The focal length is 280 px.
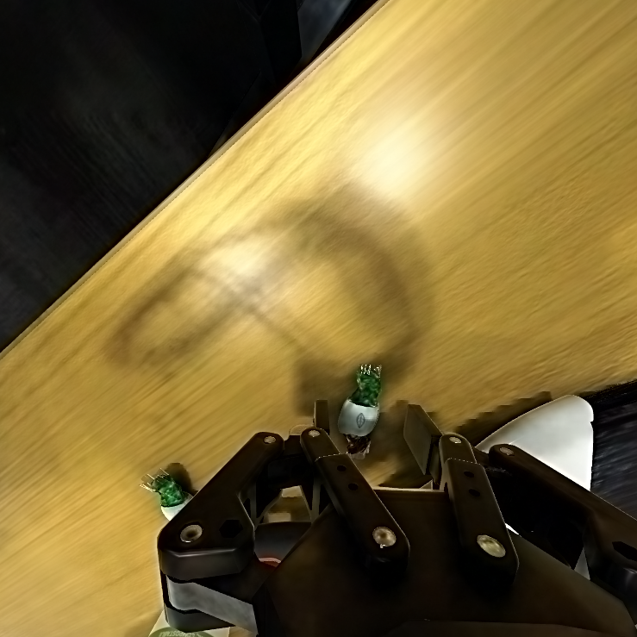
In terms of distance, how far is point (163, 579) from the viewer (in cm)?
6.1

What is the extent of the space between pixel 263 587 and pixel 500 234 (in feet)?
0.573

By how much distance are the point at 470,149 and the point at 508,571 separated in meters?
0.162

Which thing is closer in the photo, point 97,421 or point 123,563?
point 97,421

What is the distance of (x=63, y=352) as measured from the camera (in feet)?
0.539

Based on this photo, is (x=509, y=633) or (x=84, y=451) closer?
(x=509, y=633)

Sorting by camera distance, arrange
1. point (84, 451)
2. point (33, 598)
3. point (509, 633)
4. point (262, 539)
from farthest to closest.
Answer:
point (33, 598) → point (84, 451) → point (262, 539) → point (509, 633)

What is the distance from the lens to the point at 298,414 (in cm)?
17.2

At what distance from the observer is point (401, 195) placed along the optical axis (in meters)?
0.150

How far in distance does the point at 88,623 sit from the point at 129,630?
37mm

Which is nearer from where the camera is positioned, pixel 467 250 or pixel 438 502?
pixel 438 502

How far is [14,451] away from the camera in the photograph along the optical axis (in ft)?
0.580

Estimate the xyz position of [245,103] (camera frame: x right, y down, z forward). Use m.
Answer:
(-0.170, -0.459, 0.723)

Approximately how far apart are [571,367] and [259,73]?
0.821 meters

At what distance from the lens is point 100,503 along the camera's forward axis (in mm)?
185

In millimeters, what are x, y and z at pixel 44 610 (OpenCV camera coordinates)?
(-248, 266, 207)

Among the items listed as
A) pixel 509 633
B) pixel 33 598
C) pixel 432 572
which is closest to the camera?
pixel 509 633

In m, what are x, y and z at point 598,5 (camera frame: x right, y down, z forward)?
(0.112, -0.121, 0.139)

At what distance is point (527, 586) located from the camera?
0.056m

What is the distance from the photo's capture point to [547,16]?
139 mm

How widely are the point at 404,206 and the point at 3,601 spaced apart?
1.464 ft

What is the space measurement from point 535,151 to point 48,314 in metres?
0.265

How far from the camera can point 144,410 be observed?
0.171m
